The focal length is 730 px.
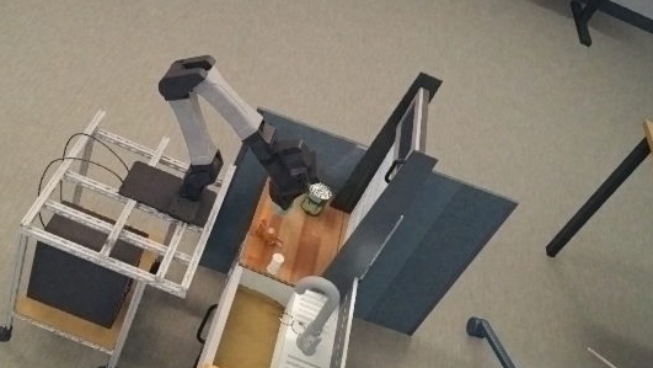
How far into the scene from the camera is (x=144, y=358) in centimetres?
216.9

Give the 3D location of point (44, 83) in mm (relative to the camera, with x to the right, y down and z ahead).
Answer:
(-1121, -401, 2830)

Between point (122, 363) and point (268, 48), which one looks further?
point (268, 48)

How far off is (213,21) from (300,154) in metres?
2.040

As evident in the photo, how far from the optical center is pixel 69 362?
2.066 metres

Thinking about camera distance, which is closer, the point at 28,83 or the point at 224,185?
the point at 224,185

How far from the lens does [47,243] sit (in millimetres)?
1728

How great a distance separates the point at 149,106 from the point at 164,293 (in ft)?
3.076

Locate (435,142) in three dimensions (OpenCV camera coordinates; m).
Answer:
(0.533, -0.206, 3.611)

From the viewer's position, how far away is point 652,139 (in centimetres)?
281.1

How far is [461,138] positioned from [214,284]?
1.741m

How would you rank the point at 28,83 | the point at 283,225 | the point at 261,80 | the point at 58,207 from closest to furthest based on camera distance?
the point at 58,207
the point at 283,225
the point at 28,83
the point at 261,80

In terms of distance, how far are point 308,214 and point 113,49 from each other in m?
1.534

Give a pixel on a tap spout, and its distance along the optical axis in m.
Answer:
[319,319], 1.693 m

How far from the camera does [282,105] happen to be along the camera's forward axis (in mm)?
3338

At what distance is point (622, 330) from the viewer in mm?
3144

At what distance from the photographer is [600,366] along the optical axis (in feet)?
9.632

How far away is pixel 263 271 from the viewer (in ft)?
6.164
